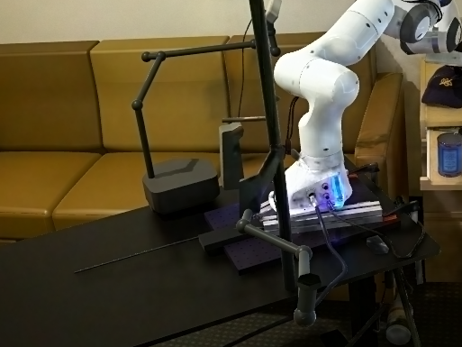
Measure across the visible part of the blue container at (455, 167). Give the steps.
Real size ≈ 13.4 cm
Edges: (449, 132), (449, 177)
Size in the image = 177 − 132 = 45 px
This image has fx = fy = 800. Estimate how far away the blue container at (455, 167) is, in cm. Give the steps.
Distance from the camera = focal length × real size / size in the image = 800 × 13.4 / 45 = 238.2 cm
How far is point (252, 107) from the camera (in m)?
3.212
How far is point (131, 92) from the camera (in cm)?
333.1
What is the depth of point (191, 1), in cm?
325.7
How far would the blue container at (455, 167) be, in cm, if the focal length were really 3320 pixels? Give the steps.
Distance from the camera = focal length × real size / size in the image = 3320 × 13.4 / 45 = 988.6 cm
